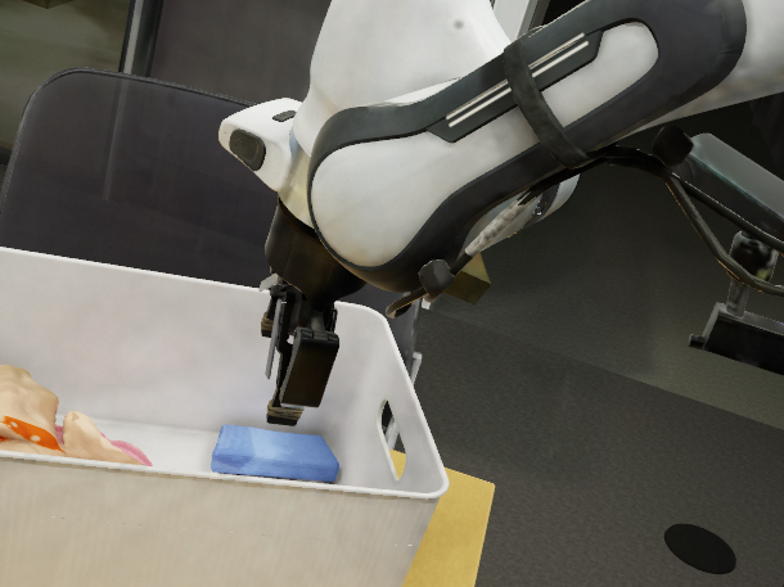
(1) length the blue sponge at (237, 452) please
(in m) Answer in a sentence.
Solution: In the real world, the longest dimension of the blue sponge at (237, 452) is about 0.110 meters.
